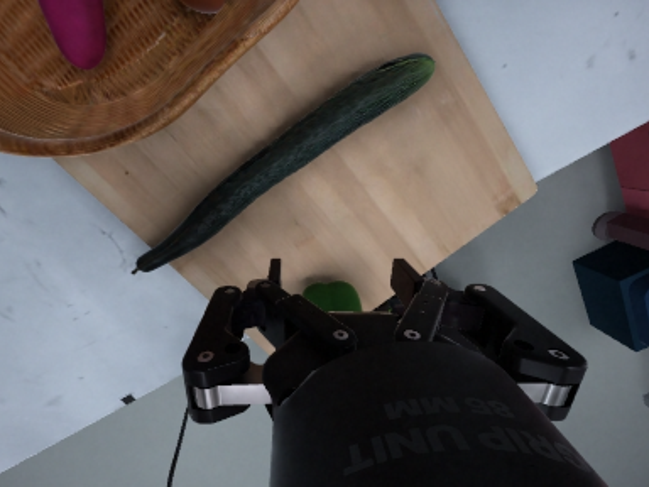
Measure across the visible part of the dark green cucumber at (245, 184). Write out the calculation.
Physical size ≈ 32.9 cm
Endpoints: (135, 263), (429, 54)
Size in the image = √((429 − 135)² + (263 − 54)²) = 361 px
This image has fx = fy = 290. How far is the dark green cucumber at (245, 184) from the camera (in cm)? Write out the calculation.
Distance from the camera = focal length × physical size ÷ size in the image = 290 × 32.9 ÷ 361 = 26.4 cm
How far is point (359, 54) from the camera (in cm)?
26.6
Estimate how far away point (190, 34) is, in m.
0.248
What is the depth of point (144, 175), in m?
0.294
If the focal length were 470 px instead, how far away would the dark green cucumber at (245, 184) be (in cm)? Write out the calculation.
Distance from the camera = focal length × physical size ÷ size in the image = 470 × 32.9 ÷ 361 = 42.8 cm
